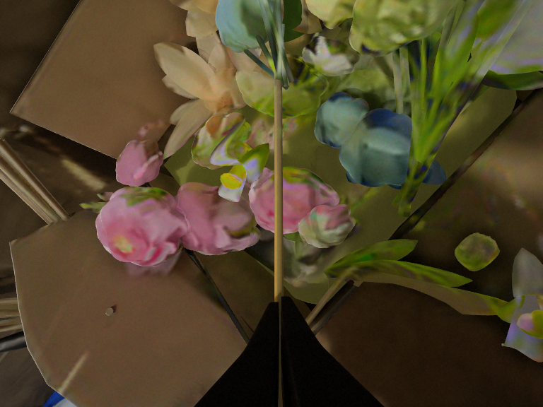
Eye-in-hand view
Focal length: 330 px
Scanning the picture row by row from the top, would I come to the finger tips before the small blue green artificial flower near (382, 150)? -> No
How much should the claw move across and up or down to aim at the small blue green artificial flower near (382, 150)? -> Right 4.4 cm, then up 4.4 cm
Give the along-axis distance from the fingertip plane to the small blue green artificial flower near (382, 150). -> 4.9 cm
